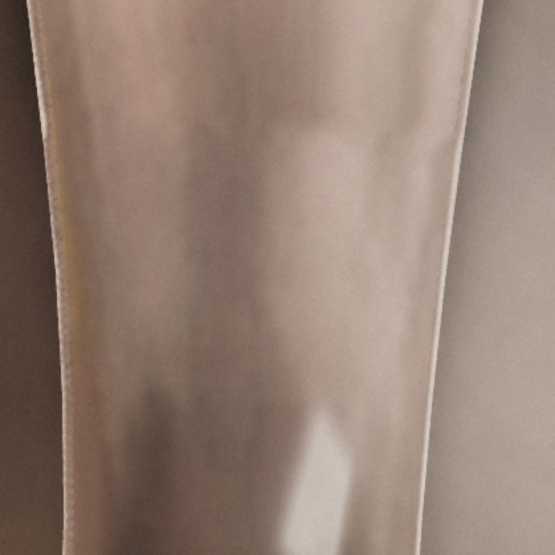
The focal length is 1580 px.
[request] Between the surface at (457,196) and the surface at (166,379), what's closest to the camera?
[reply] Going with the surface at (166,379).
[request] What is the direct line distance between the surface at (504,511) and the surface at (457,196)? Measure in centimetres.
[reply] Best guess: 2 cm.
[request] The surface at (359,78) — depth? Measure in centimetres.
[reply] 5 cm.
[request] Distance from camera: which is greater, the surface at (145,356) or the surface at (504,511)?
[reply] The surface at (504,511), it's more distant.
